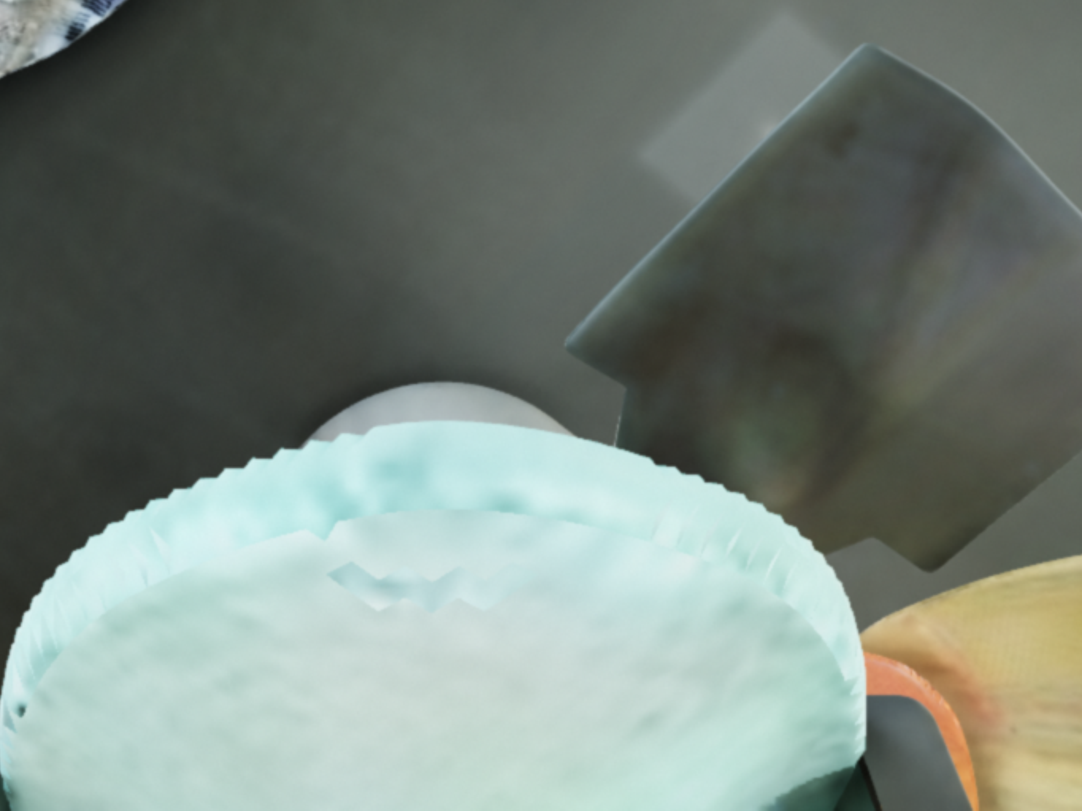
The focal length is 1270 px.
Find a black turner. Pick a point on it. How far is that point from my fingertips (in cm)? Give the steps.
Where the fingertips would meet: at (430, 737), depth ≈ 9.5 cm
Black turner: at (941, 294), depth ≈ 21.9 cm
Forward = object depth - fingertip depth = 21.9 - 9.5 = 12.4 cm
Right of the fingertips ≈ 9.1 cm
Down from the fingertips ≈ -3.9 cm
Straight-line distance = √(forward² + right² + down²) = √(12.4² + 9.1² + (-3.9)²) = 15.9 cm
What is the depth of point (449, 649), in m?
0.065
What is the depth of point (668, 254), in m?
0.231
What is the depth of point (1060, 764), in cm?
23.8
